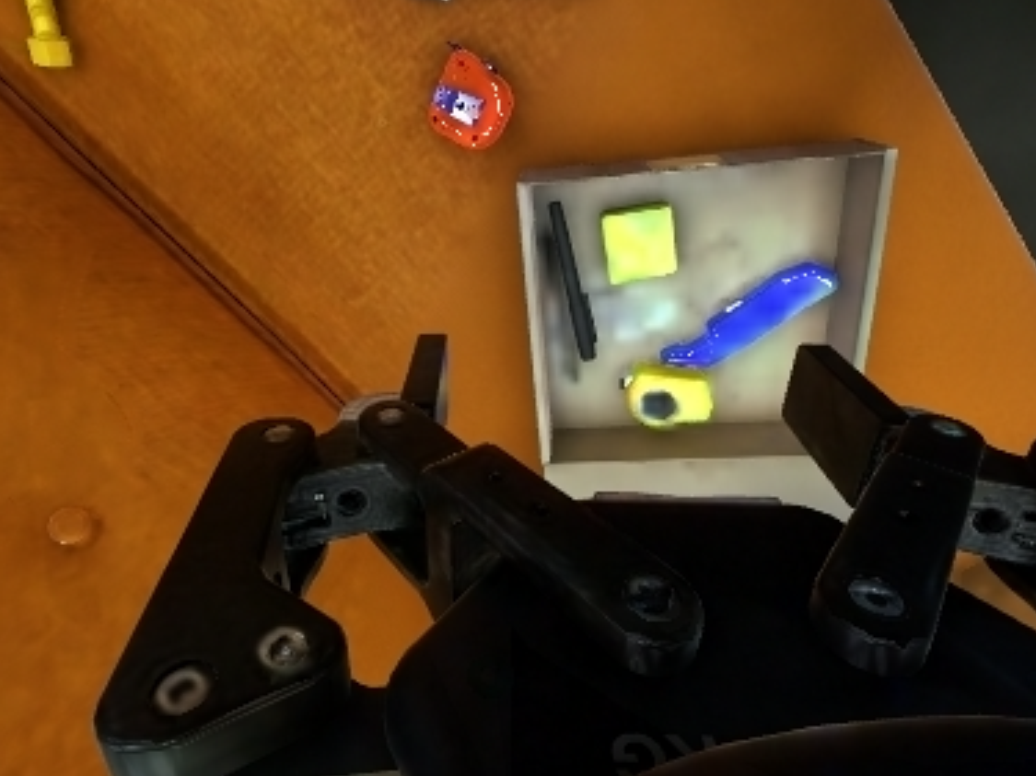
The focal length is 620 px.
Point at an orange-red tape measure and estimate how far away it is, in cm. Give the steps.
Position in the image: (468, 81)
Endpoints: (449, 137), (488, 61)
Apparent size = √((488 - 449)² + (137 - 61)²) = 85 px
Actual size ≈ 5.7 cm
Distance = focal length · actual size / apparent size = 620 · 5.7 / 85 = 41.6 cm
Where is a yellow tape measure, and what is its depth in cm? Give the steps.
Position in the image: (658, 401)
Endpoints: (627, 393), (709, 393)
Apparent size = 709 - 627 = 82 px
Actual size ≈ 6.7 cm
Distance = focal length · actual size / apparent size = 620 · 6.7 / 82 = 50.7 cm
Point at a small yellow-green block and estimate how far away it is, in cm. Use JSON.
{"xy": [647, 233], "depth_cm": 46.5}
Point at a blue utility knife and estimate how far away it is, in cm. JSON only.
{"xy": [772, 296], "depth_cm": 47.9}
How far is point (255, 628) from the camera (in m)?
0.069
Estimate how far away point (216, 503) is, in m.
0.089
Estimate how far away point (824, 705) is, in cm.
6.5
